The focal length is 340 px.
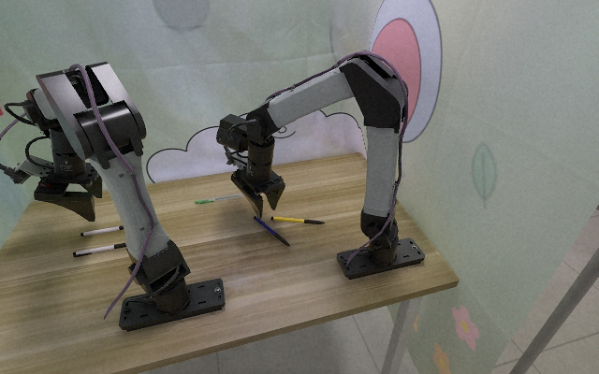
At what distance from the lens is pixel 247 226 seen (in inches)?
35.43

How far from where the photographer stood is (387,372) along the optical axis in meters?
1.04

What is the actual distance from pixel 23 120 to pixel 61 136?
0.270 feet

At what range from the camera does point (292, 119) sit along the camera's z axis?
0.66m

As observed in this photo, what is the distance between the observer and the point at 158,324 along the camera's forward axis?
66.4cm

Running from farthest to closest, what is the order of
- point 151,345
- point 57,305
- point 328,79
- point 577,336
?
point 577,336
point 57,305
point 151,345
point 328,79

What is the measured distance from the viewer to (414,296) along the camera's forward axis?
29.03 inches

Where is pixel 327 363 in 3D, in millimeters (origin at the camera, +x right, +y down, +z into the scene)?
(109, 700, 1342)

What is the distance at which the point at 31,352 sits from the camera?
0.62 metres

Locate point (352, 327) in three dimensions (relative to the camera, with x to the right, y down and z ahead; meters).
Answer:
(0.229, 0.611, 1.468)

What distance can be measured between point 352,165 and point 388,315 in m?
0.78

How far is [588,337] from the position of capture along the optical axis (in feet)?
4.70

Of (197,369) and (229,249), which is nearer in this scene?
(229,249)

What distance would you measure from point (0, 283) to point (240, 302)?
538 millimetres

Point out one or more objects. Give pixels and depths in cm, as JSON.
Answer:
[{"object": "white pen", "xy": [123, 246], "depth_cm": 83.1}]

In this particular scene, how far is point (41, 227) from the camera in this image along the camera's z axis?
897 millimetres

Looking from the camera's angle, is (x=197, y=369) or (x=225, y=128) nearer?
(x=225, y=128)

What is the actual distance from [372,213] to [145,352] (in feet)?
1.65
